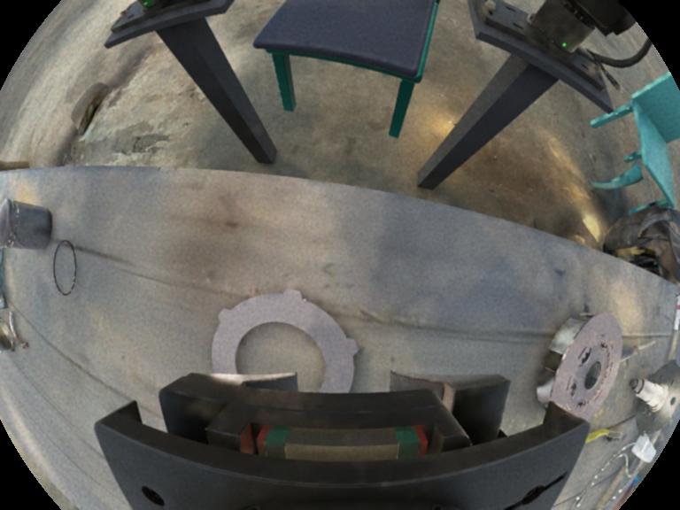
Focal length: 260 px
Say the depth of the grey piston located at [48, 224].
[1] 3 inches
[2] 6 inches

[2]

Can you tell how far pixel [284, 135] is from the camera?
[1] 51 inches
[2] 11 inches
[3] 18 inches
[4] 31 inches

[4]

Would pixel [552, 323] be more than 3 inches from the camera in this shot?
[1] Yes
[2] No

[1]

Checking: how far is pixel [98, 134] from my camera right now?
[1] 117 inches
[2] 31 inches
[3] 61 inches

[2]

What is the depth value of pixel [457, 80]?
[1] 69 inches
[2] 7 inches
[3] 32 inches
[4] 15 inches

[3]

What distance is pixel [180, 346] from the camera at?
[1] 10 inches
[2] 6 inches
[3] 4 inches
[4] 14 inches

[2]

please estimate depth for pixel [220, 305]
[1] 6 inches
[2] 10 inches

[1]

